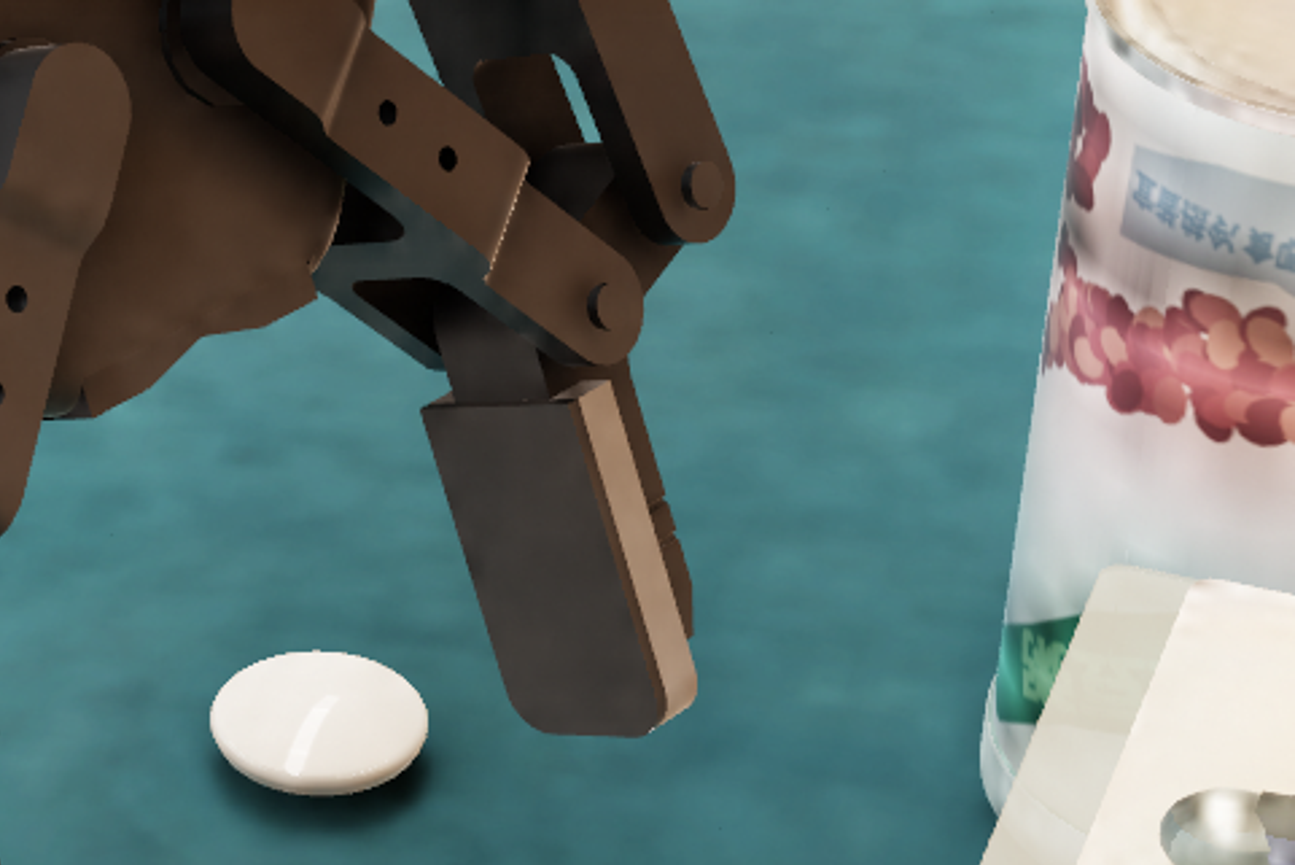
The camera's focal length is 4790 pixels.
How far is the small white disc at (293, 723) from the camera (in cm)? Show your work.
Physical size ≈ 3.0 cm
Edge pixels: (210, 723), (427, 723)
Size in pixels = 427 - 210 = 217 px
Distance = focal length · physical size / size in pixels = 4790 · 3.0 / 217 = 66.2 cm
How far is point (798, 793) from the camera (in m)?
0.656
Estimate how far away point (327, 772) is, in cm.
64.6
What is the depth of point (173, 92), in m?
0.452
